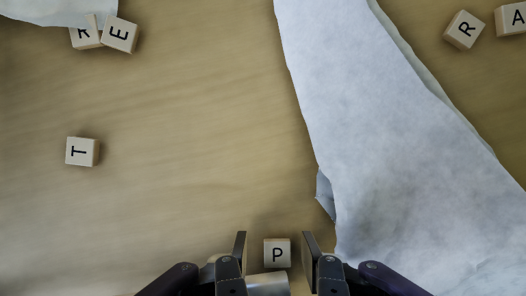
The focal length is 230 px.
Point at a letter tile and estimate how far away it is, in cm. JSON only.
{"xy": [280, 257], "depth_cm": 16.3}
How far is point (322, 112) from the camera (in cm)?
14.3
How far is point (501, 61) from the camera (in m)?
0.162
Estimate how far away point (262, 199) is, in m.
0.167
